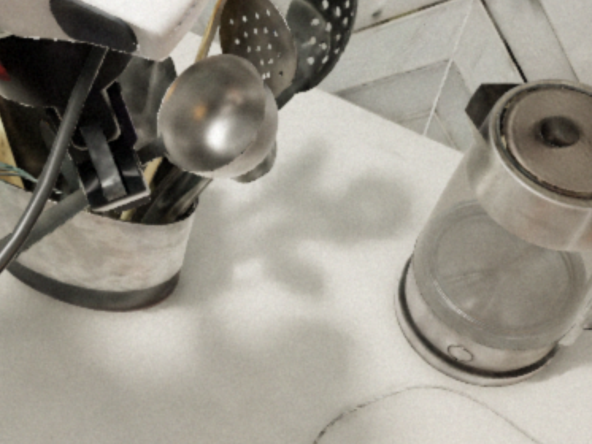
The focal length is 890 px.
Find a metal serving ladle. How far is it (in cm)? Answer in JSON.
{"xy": [207, 140], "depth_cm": 52.2}
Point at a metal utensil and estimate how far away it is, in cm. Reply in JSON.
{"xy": [202, 184], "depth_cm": 65.4}
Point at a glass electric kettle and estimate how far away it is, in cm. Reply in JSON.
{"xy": [535, 195], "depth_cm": 59.8}
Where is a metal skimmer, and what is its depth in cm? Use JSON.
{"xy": [229, 32], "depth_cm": 63.2}
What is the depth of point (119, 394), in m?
0.738
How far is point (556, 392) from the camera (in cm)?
78.5
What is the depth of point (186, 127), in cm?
51.7
